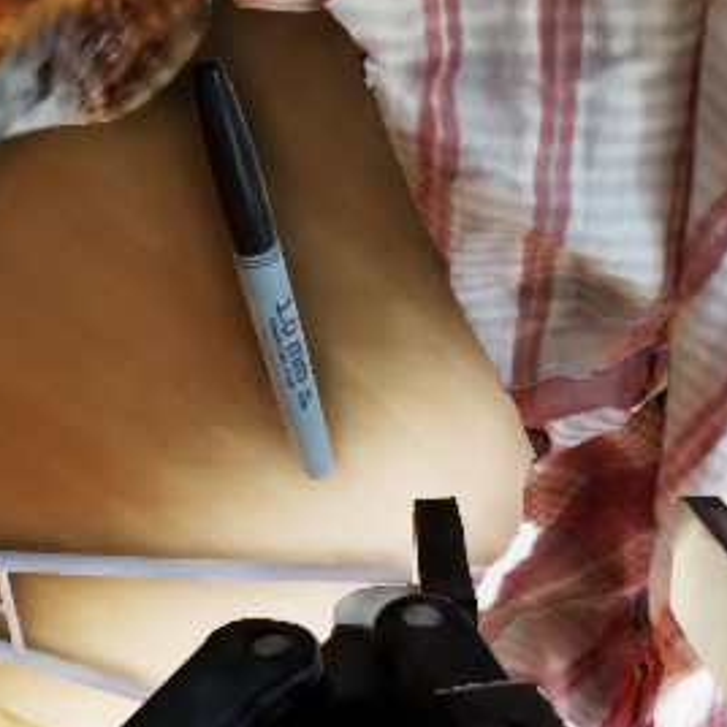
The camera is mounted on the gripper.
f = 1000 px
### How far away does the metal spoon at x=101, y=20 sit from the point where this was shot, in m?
0.225 metres

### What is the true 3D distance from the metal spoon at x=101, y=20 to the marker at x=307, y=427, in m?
0.125 metres

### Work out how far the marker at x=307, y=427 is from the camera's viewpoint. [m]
0.293 metres

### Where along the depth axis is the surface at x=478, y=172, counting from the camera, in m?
0.225 metres

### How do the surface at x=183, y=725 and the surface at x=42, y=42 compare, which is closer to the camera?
the surface at x=183, y=725

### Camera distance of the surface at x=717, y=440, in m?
0.262 metres

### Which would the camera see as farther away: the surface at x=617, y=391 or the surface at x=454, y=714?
the surface at x=617, y=391

